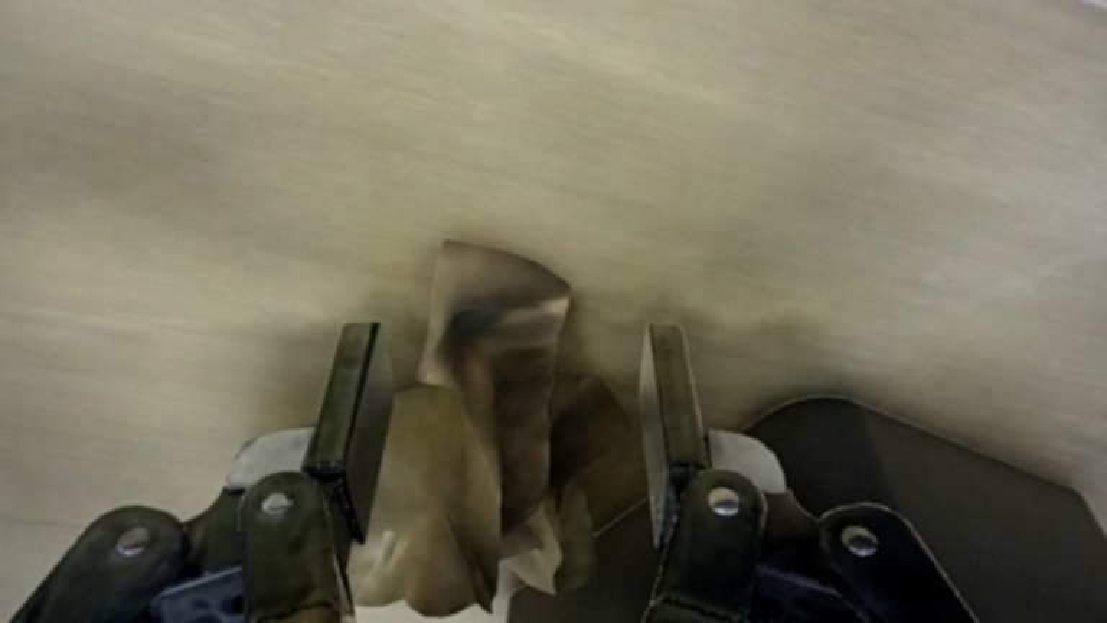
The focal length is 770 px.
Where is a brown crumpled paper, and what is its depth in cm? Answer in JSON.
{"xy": [486, 342], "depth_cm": 14.6}
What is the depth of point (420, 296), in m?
0.16
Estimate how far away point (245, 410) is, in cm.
18.9
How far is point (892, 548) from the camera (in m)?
0.11
